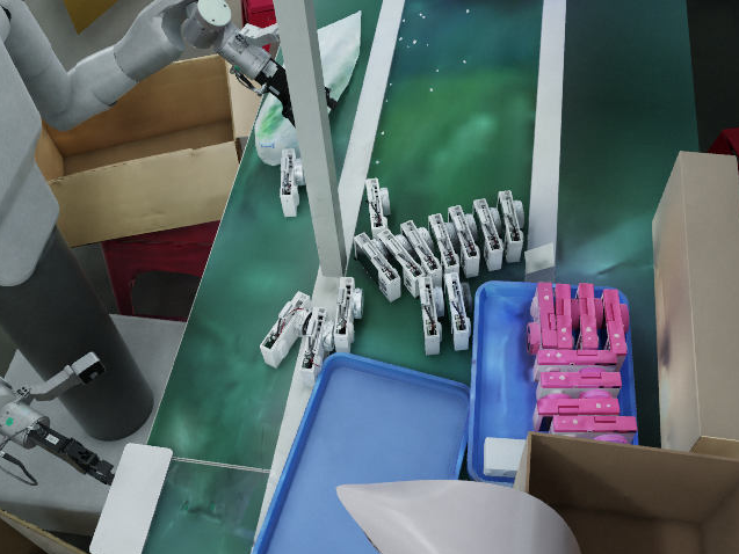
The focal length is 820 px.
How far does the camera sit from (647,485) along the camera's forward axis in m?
1.06

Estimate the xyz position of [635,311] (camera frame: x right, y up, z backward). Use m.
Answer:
(0.442, -0.057, -1.356)

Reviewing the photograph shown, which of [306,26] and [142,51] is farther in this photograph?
[142,51]

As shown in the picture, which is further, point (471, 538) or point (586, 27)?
point (586, 27)

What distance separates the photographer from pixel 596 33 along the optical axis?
1750 millimetres

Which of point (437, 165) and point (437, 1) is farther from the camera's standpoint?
point (437, 1)

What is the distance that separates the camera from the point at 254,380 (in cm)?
131.9

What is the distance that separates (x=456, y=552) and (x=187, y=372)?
607 millimetres

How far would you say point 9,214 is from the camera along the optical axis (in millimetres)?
1192

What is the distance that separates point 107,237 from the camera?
1709 mm

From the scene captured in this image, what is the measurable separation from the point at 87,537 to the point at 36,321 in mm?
785

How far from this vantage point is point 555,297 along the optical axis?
51.30 inches

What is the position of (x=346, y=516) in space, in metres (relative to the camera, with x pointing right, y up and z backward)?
(-0.034, -0.348, -1.189)

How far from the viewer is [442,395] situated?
51.00 inches

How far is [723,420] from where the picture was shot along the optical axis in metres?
1.04

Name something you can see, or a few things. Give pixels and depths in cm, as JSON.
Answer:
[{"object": "white phone", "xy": [115, 527], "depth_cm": 118.5}]

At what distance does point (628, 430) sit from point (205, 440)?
2.066ft

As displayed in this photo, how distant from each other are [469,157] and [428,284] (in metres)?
0.34
